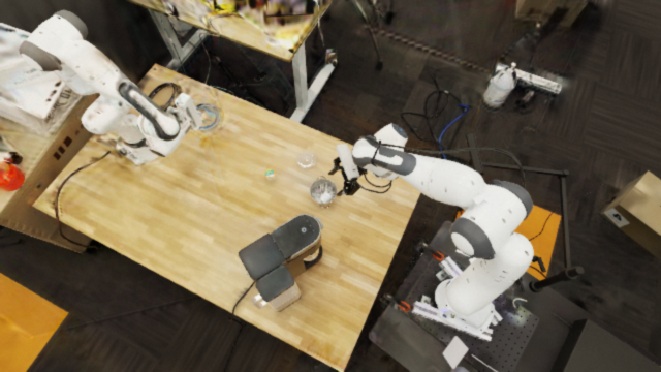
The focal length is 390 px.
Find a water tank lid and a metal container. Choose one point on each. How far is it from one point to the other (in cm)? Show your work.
Water tank lid: pixel (276, 278), depth ≈ 128.2 cm
Metal container: pixel (316, 196), depth ≈ 173.7 cm
Difference across the image ≈ 28.4 cm
Depth difference = 173.7 - 128.2 = 45.5 cm
Distance = √(difference across the image² + depth difference²) = √(28.4² + 45.5²) = 53.6 cm
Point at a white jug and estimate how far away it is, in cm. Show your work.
Position in the image: (503, 86)
Edges: (489, 101), (515, 64)
Apparent size = √((515 - 489)² + (101 - 64)²) = 45 px
Physical size ≈ 32.1 cm
Distance from the camera = focal length · physical size / apparent size = 390 · 32.1 / 45 = 278.2 cm
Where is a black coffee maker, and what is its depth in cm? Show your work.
Position in the image: (261, 253)
Edges: (249, 274), (321, 231)
Apparent size = √((321 - 249)² + (274 - 231)²) = 84 px
Physical size ≈ 28.1 cm
Distance from the camera = focal length · physical size / apparent size = 390 · 28.1 / 84 = 130.5 cm
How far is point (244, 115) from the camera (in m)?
1.923
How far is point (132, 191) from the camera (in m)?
1.753
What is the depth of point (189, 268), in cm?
160.7
